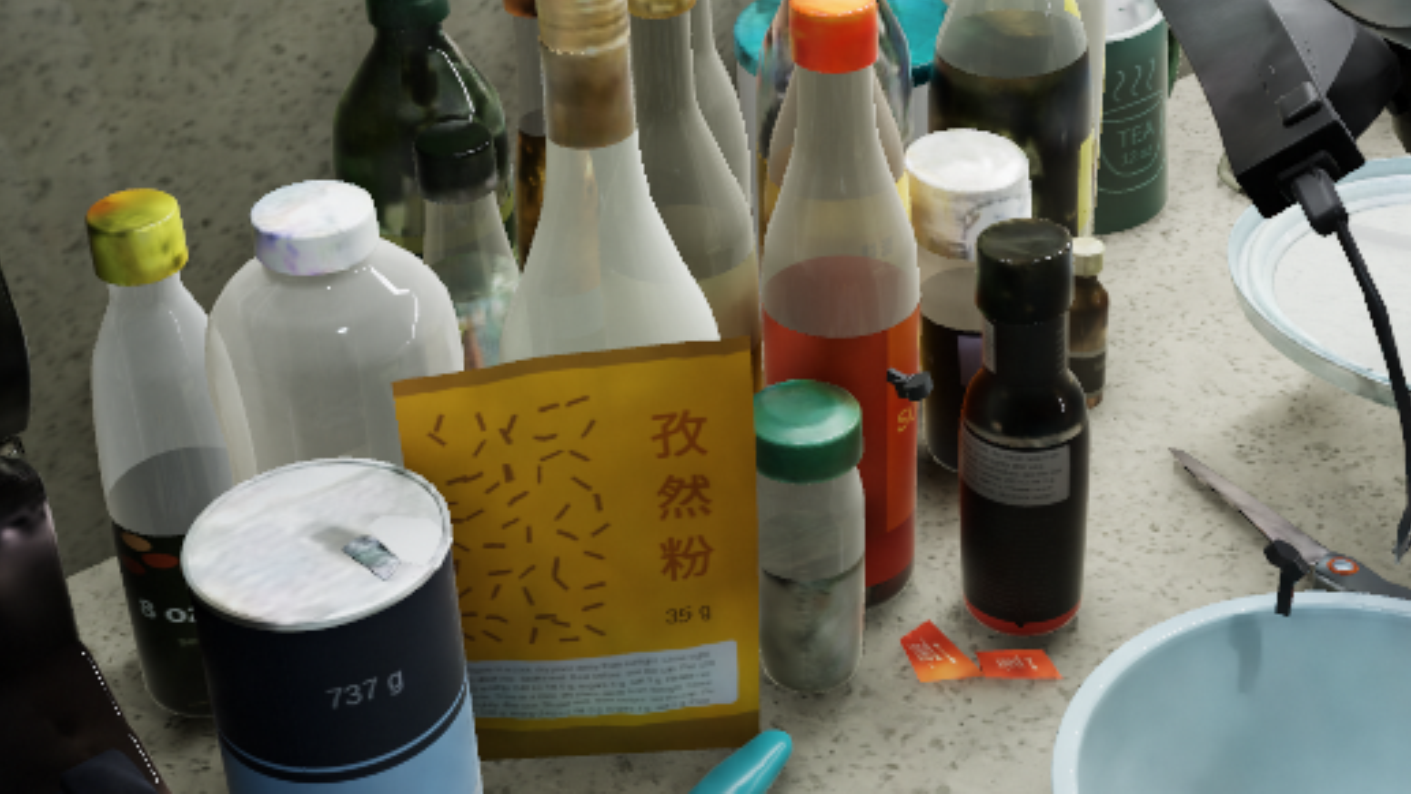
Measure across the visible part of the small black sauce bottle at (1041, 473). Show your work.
Real size ≈ 4.7 cm
Edge pixels: (957, 473), (1088, 473)
Apparent size = 1088 − 957 = 131 px
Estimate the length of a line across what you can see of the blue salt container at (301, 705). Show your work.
Real size ≈ 8.1 cm
Edge pixels: (199, 651), (460, 619)
Apparent size = √((460 − 199)² + (651 − 619)²) = 263 px
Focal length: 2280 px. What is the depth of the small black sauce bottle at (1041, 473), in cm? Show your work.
Distance = focal length × real size / apparent size = 2280 × 4.7 / 131 = 81.8 cm
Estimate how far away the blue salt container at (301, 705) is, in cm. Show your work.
Distance = focal length × real size / apparent size = 2280 × 8.1 / 263 = 70.2 cm
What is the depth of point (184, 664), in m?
0.832
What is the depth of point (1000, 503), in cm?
83.1
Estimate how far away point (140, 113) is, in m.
0.876
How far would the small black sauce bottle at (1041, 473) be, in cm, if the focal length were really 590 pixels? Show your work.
Distance = focal length × real size / apparent size = 590 × 4.7 / 131 = 21.2 cm
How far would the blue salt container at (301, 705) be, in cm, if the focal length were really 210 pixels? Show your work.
Distance = focal length × real size / apparent size = 210 × 8.1 / 263 = 6.5 cm
